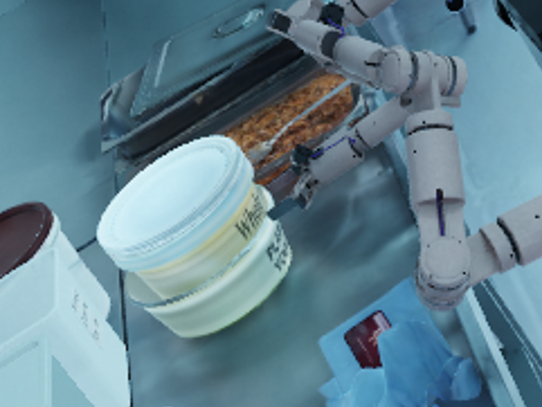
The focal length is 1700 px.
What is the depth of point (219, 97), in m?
3.473
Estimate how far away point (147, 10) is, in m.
4.416
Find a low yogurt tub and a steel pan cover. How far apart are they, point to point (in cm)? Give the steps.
Low yogurt tub: at (223, 295), depth ≈ 283.6 cm
Steel pan cover: at (230, 43), depth ≈ 349.2 cm
Difference in the image plane ≈ 49.9 cm
Depth difference = 349.2 − 283.6 = 65.6 cm
Total distance = √(difference in the image plane² + depth difference²) = √(49.9² + 65.6²) = 82.4 cm
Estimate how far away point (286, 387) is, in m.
2.634
